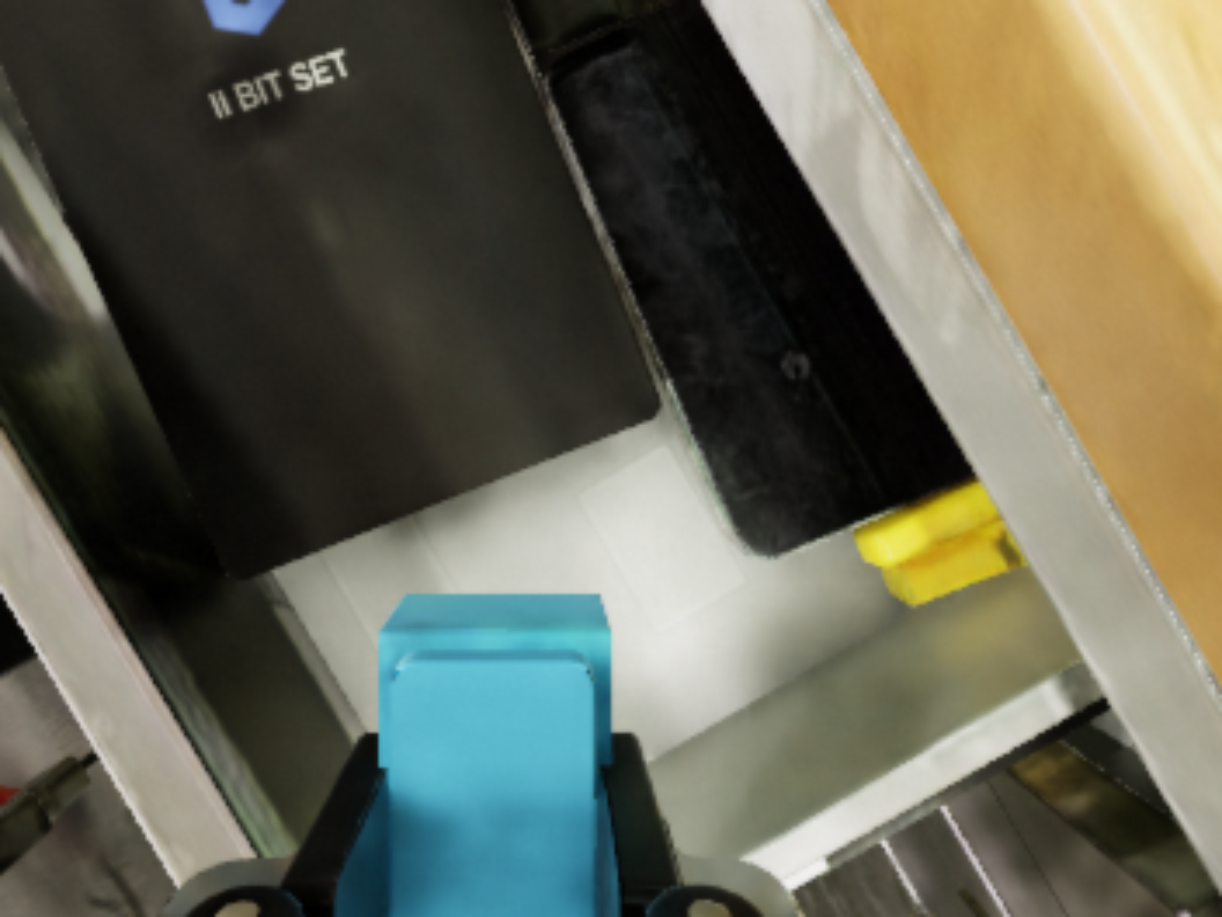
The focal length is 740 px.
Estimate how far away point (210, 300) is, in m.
0.19
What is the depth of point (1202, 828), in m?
0.14
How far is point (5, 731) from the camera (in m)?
1.05
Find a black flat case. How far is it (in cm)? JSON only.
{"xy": [282, 78], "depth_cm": 19.0}
